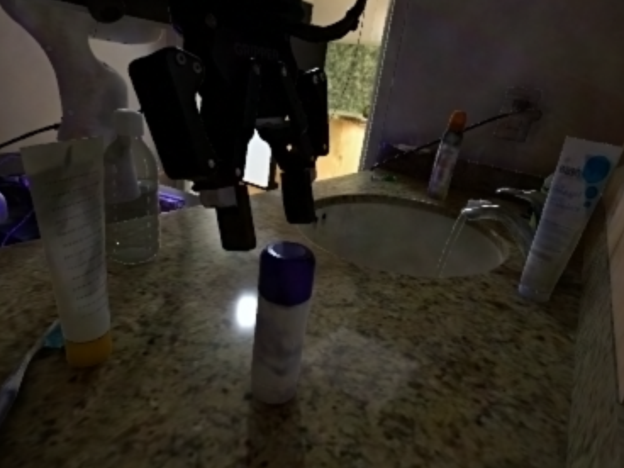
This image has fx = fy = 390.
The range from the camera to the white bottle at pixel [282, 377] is 0.26 metres.
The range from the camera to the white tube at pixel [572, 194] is 0.45 metres.
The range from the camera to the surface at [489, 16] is 0.95 metres.
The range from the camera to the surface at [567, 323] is 0.45 metres.
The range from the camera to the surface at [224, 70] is 0.20 metres.
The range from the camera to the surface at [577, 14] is 0.86 metres.
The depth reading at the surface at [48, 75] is 1.30 metres.
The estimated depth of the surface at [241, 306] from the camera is 0.39 metres.
